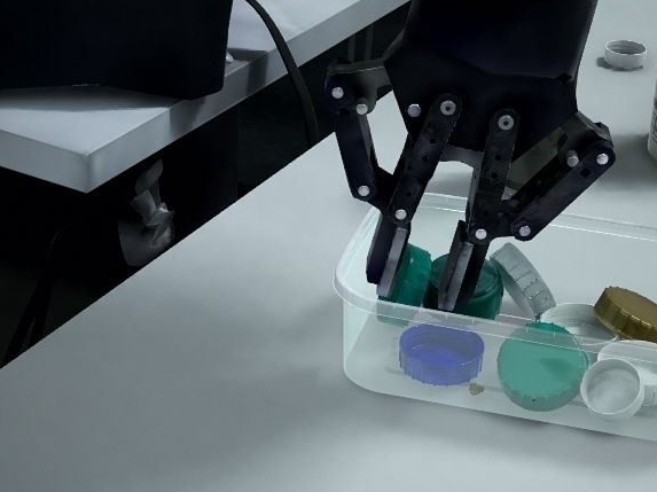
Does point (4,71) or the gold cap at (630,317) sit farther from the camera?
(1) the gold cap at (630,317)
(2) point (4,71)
2
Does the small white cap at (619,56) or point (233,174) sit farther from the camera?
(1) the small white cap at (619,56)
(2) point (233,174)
2
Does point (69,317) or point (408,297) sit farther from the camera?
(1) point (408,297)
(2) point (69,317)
2
